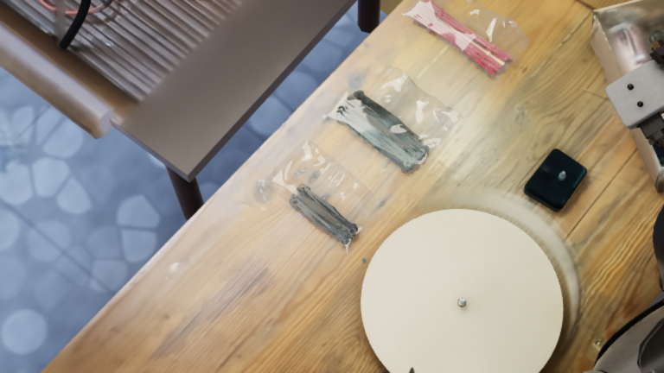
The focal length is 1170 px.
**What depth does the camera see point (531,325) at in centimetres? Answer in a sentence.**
From the viewpoint of this photo, point (531,325) is 120 centimeters away.

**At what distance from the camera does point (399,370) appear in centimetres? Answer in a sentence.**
Along the camera's viewing axis, point (399,370) is 119 centimeters out.

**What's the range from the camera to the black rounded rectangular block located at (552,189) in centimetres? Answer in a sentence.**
The depth at the black rounded rectangular block located at (552,189) is 127 centimeters.

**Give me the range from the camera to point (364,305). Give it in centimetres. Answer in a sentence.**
The picture puts point (364,305) at a depth of 121 centimeters.

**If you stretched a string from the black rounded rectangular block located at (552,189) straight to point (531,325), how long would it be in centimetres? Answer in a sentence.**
The segment joining the black rounded rectangular block located at (552,189) and point (531,325) has a length of 16 centimeters.

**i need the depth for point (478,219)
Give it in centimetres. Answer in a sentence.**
In this image, the depth of point (478,219) is roughly 125 centimeters.

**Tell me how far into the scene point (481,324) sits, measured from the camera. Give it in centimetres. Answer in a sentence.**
By my estimate, point (481,324) is 120 centimeters from the camera.

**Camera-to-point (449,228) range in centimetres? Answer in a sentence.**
The range from the camera to point (449,228) is 124 centimeters.

